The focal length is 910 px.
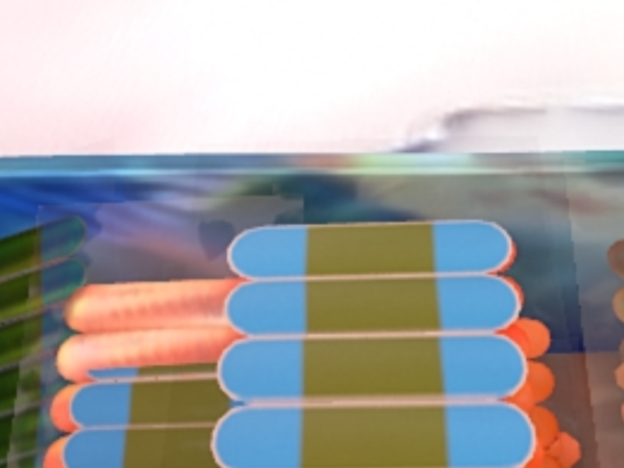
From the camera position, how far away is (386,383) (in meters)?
0.181

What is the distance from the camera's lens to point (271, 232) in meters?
0.206

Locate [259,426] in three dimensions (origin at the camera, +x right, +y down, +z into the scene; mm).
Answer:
(-10, 38, 177)

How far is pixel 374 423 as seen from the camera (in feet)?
0.575

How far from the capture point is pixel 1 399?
0.291m

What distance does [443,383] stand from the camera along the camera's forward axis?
0.590 ft

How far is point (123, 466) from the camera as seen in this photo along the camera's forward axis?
249 mm

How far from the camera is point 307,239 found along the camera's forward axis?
0.669 feet

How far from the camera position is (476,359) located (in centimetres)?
18.3

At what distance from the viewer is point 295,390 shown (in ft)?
0.594
